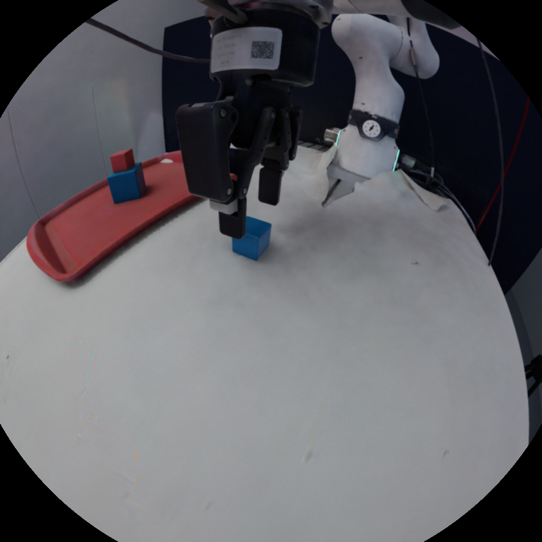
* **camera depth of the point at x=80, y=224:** 23.3cm
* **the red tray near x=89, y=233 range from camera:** 21.7cm
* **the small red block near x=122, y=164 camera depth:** 24.4cm
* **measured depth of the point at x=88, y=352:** 11.9cm
